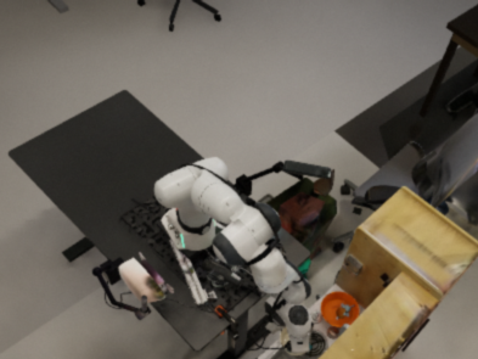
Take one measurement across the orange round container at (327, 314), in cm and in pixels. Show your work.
True size ~ 15.0 cm
Edges: (327, 321), (352, 296)
Apparent size = sqrt((352 - 327)**2 + (321 - 296)**2) = 35 px
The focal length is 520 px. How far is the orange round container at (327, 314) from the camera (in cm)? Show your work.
Distance from the camera = focal length * true size / apparent size = 520 * 15.0 / 35 = 222.9 cm
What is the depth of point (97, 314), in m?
2.66
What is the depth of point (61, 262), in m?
2.79
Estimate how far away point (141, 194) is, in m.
2.17
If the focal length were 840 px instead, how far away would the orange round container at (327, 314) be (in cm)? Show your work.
Distance from the camera = focal length * true size / apparent size = 840 * 15.0 / 35 = 360.0 cm
